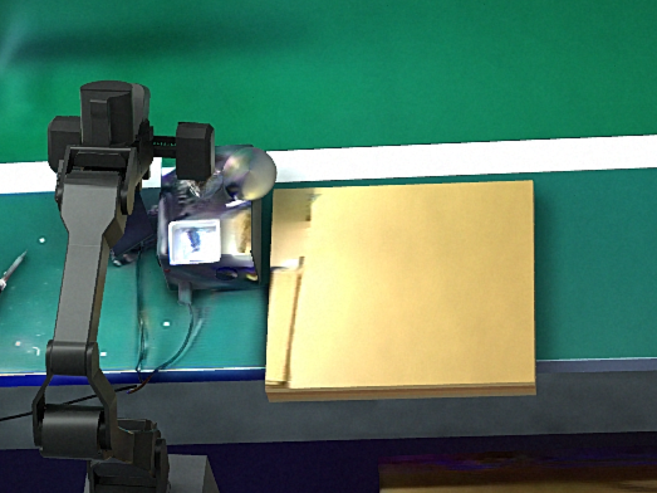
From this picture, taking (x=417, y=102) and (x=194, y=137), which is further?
(x=417, y=102)

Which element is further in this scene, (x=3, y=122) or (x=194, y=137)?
(x=3, y=122)

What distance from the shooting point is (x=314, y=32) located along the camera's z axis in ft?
12.35

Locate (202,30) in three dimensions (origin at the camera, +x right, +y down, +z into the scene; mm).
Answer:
(-160, -275, 3785)

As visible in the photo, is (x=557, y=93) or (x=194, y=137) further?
(x=557, y=93)

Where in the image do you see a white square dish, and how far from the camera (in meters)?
[186,244], 3.522 meters

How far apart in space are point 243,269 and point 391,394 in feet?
0.78

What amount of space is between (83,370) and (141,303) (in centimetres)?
52.5

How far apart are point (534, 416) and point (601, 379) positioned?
0.368ft

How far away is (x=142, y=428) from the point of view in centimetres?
333.4

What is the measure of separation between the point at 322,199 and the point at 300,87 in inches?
7.80

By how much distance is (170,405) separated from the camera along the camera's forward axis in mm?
4333

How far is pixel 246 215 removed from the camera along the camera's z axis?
3535mm

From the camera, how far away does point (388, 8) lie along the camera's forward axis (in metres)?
3.77

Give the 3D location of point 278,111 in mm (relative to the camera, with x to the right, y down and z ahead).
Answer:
(-63, -169, 3710)

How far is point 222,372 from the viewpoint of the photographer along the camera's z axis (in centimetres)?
354.3

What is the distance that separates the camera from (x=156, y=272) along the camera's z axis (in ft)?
11.85

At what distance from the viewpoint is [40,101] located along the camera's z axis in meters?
3.76
